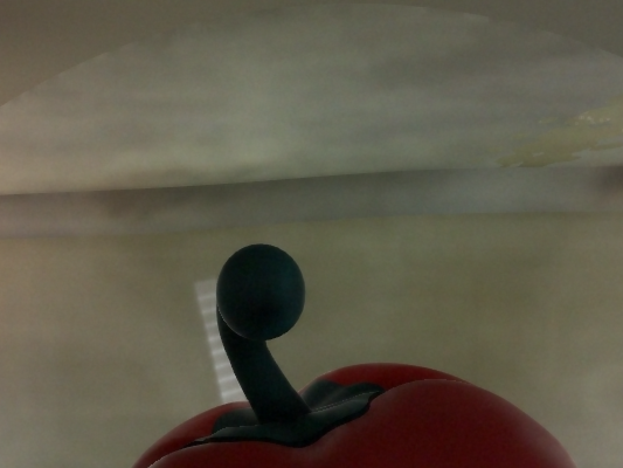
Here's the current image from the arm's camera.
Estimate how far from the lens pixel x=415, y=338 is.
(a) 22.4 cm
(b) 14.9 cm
b
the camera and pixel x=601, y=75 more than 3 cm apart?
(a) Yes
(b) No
a
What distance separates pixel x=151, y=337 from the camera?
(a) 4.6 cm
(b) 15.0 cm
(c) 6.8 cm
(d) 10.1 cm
b
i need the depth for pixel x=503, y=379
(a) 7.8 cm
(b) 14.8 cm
b
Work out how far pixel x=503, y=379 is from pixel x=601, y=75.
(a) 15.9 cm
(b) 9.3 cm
b
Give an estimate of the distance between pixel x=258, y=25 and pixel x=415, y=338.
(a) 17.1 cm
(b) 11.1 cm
b
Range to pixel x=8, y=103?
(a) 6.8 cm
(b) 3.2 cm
a
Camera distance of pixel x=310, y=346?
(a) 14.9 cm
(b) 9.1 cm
a
